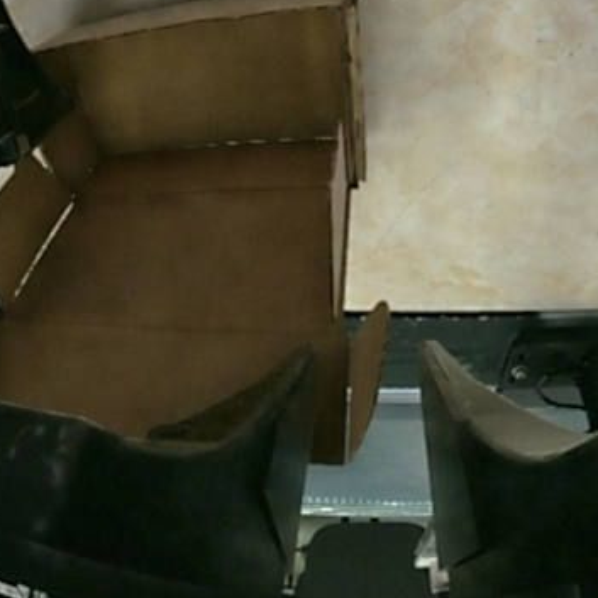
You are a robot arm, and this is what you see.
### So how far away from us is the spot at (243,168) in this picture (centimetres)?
Looks like 25.7 cm.

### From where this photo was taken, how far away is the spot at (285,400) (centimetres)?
Looks like 10.7 cm.

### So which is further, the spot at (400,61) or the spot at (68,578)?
The spot at (400,61) is the farther one.

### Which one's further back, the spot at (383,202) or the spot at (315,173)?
That would be the spot at (383,202).

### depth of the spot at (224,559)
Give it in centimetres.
Around 6.8 cm.

